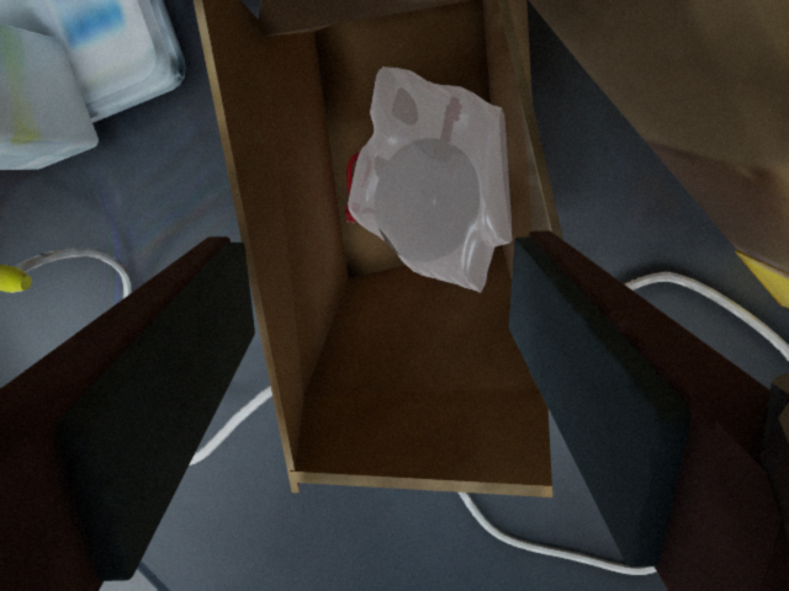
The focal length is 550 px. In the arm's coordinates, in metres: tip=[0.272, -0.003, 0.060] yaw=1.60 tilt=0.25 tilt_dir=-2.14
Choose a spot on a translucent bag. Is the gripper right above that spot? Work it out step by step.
Translucent bag: pixel (432, 201)
Where the gripper would land: (445, 219)
Offset right in the picture: about -0.007 m
Offset up in the picture: about 0.007 m
Picture right, in the arm's axes = (cos(yaw), sin(yaw)) = (cos(1.60), sin(1.60)) = (-0.029, 1.000)
Picture up, in the arm's axes = (-sin(yaw), cos(yaw)) = (-1.000, -0.029)
Move = offset right * picture right + offset up * picture up = -0.007 * (-0.029, 1.000) + 0.007 * (-1.000, -0.029) = (-0.007, -0.007) m
New position = tip + move = (0.272, -0.003) + (-0.007, -0.007) = (0.265, -0.010) m
Distance to move = sqrt((-0.007)^2 + (-0.007)^2) = 0.010 m
Lined up (within 0.02 m)? 0.010 < 0.02, so yes
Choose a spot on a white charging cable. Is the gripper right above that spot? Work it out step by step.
White charging cable: pixel (15, 283)
Where the gripper would land: (445, 219)
Offset right in the picture: about -0.161 m
Offset up in the picture: about -0.019 m
Picture right, in the arm's axes = (cos(yaw), sin(yaw)) = (cos(1.60), sin(1.60)) = (-0.029, 1.000)
Picture up, in the arm's axes = (-sin(yaw), cos(yaw)) = (-1.000, -0.029)
Move = offset right * picture right + offset up * picture up = -0.161 * (-0.029, 1.000) + (-0.019) * (-1.000, -0.029) = (0.024, -0.160) m
New position = tip + move = (0.272, -0.003) + (0.024, -0.160) = (0.296, -0.163) m
Distance to move = sqrt(0.024^2 + (-0.160)^2) = 0.162 m
Lined up (within 0.02 m)? 0.162 >= 0.02, so no
